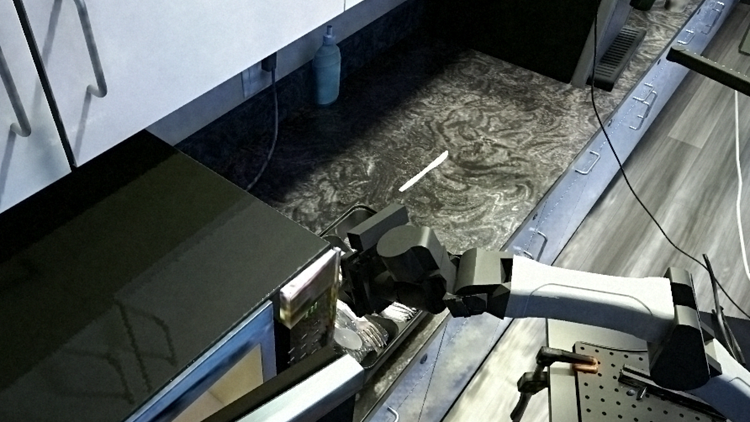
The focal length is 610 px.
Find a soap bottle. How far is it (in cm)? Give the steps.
Position in the image: (321, 70)
Edge pixels: (326, 31), (326, 105)
Apparent size = 105 - 31 = 74 px
Real size ≈ 18.0 cm
Depth = focal length · real size / apparent size = 610 · 18.0 / 74 = 148.4 cm
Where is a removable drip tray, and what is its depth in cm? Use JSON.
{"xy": [607, 81], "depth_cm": 159.4}
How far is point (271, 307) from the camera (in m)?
0.660
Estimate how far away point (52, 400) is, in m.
0.569
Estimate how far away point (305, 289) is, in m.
0.687
